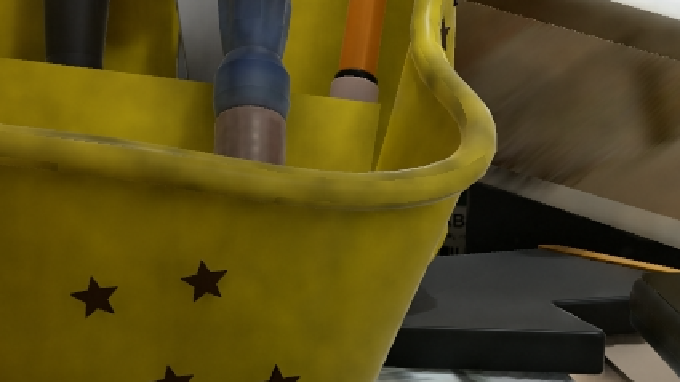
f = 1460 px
Which of the point at (549, 56) or the point at (509, 341) is the shorter distance from the camera? Answer: the point at (509, 341)
What's the depth of the point at (471, 219) in this frame? Answer: about 379 mm
Need the farther of the point at (232, 219) and the point at (229, 87) from the camera. Answer: the point at (229, 87)
Find the distance between the orange screwdriver at (354, 66) and the camera. Answer: about 312 mm
I'd like to know the distance between the point at (509, 341) and the orange screwdriver at (354, 66). Answer: about 68 mm
Let me know the depth of the point at (373, 66). Answer: about 314 mm
I need the actual distance from the point at (471, 219) to the point at (232, 219), not the on-screen one. Answer: about 164 mm
Quick one: depth of the point at (487, 330)? Answer: about 292 mm
